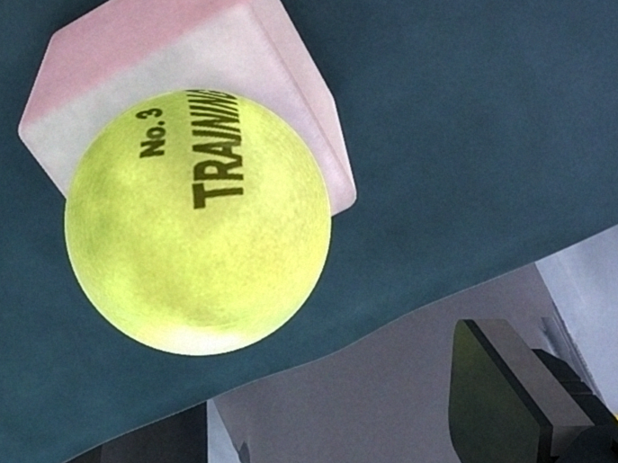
<question>How much distance separates the camera from the yellow tennis ball at (223, 173) (centimeters)? Reply in plain English.</question>
<answer>The distance between the lens and the yellow tennis ball at (223, 173) is 20.4 centimeters.</answer>
<question>How far is the spot at (324, 141) from me, looking through this camera (centimeters)? Reply in plain English.</question>
<answer>From where the picture was taken, the spot at (324, 141) is about 26.0 centimeters away.</answer>
<question>Where along the depth axis is the spot at (232, 303), counting from the camera (centimeters)? Reply in plain English.</question>
<answer>The range from the camera to the spot at (232, 303) is 20.9 centimeters.</answer>
<question>What's the camera depth reading for the spot at (104, 232) (centimeters)? Reply in plain English.</question>
<answer>The z-distance from the camera to the spot at (104, 232) is 20.6 centimeters.</answer>
<question>does the spot at (608, 347) exceed 60 centimeters in distance from the camera</question>
<answer>yes</answer>
